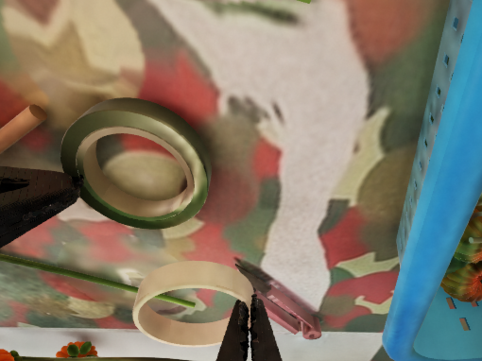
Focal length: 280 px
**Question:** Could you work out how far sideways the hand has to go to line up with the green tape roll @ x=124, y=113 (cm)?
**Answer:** Left by 4.6 centimetres

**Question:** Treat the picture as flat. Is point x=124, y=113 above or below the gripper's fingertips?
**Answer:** Above

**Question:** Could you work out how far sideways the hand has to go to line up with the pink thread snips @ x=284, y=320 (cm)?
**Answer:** Right by 2.7 centimetres

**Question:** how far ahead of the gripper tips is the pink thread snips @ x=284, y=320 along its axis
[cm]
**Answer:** 4.2 centimetres

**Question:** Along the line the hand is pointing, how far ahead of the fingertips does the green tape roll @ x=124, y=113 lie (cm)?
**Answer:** 3.9 centimetres

